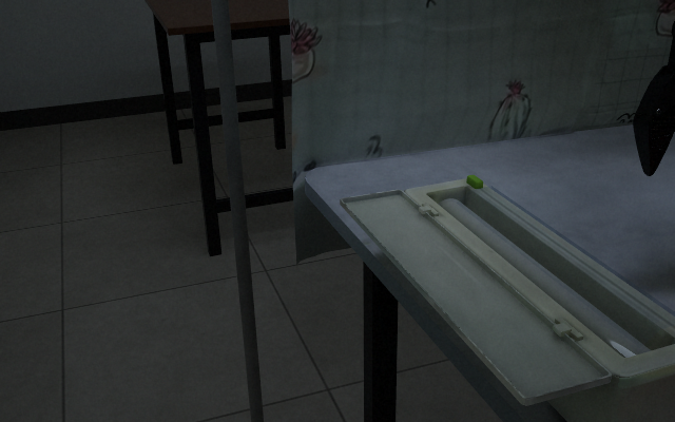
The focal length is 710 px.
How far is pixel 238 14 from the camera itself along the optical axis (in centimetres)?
208.4

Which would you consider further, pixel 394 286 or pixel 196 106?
pixel 196 106

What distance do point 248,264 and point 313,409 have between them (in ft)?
2.216

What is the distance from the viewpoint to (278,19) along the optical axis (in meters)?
2.008

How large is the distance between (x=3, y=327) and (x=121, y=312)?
12.47 inches

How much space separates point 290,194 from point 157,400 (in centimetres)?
85.6

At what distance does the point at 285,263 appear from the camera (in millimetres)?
2250

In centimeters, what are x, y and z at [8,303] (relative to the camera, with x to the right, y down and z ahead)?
(-96.0, 27.0, 207.1)

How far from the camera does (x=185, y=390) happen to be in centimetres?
170.6

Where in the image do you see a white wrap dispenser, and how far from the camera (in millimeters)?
(580, 388), 461 millimeters

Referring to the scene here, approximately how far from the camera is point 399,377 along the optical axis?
1736 mm

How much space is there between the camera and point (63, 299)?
2086mm

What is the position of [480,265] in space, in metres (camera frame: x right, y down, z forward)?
(0.123, 0.047, 0.609)

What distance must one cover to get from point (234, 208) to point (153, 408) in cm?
81.8

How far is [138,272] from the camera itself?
221.5cm

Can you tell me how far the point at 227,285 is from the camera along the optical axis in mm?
2137

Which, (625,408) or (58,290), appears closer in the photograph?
(625,408)

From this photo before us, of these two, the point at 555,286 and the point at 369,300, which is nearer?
the point at 555,286
